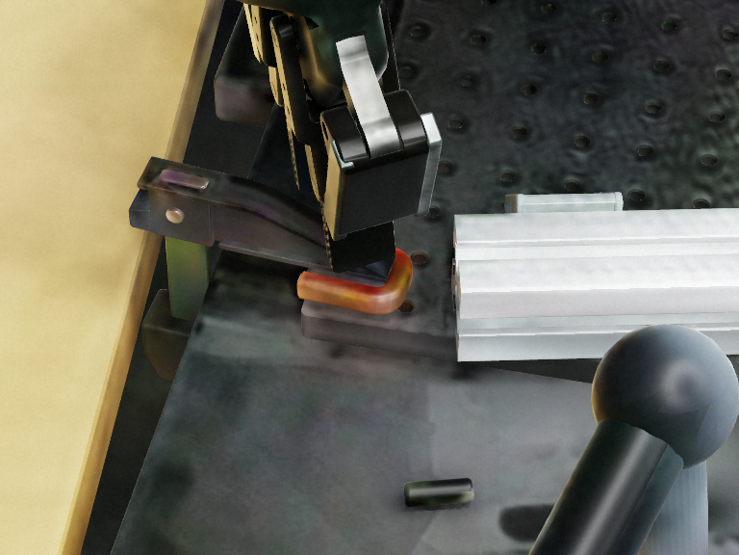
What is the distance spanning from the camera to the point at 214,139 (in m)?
2.170

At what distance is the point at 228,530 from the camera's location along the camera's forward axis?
0.918 m

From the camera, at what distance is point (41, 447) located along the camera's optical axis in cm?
96.2

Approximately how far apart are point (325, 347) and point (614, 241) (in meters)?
0.117

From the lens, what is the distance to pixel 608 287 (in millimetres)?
929

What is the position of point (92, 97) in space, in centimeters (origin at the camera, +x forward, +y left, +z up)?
(109.3, 11.6, 7.5)

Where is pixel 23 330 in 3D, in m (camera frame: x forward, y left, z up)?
(1.002, 0.133, -0.021)

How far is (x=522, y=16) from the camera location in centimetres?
108.7

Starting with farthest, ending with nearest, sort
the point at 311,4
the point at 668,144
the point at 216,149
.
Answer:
the point at 216,149, the point at 668,144, the point at 311,4

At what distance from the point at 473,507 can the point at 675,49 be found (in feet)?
0.808

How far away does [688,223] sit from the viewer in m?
0.950

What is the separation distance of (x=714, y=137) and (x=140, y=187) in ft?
0.764

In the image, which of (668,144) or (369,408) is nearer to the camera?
(369,408)

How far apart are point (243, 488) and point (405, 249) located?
12.2cm

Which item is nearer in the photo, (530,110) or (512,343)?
(512,343)

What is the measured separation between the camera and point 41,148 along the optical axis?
1072 millimetres

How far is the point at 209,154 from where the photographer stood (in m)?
2.157
